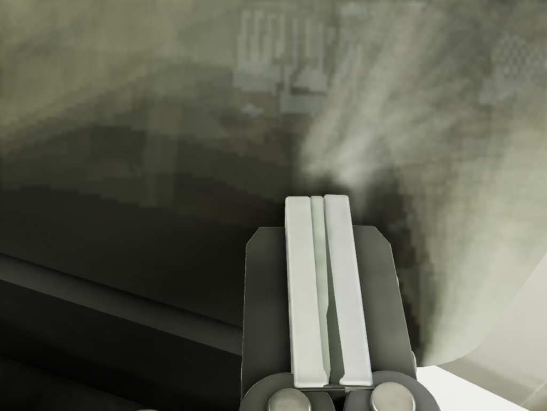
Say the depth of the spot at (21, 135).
The spot at (21, 135) appears at a camera distance of 11.6 centimeters.
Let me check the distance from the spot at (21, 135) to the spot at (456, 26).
The spot at (456, 26) lies at a distance from the spot at (21, 135) of about 9.3 centimeters.
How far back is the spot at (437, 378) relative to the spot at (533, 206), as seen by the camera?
Seen from the camera, the spot at (437, 378) lies further off than the spot at (533, 206) by about 42.6 centimeters.
